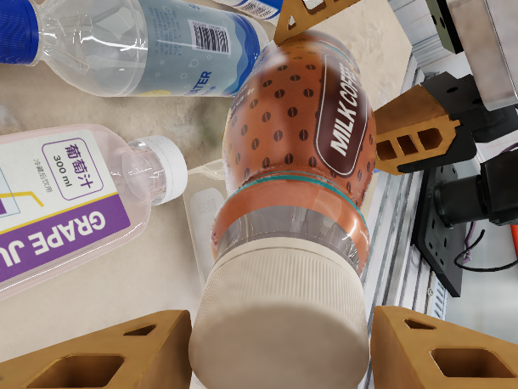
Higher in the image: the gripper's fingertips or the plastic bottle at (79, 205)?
The plastic bottle at (79, 205) is higher in the image.

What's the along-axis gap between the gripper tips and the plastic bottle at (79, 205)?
109 mm or so.

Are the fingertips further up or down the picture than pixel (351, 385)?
The fingertips are further up in the picture.

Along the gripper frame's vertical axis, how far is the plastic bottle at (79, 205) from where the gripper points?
Move 25 mm down.

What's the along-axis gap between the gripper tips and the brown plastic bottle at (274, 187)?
19 mm or so.

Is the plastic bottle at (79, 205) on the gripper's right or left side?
That's left.

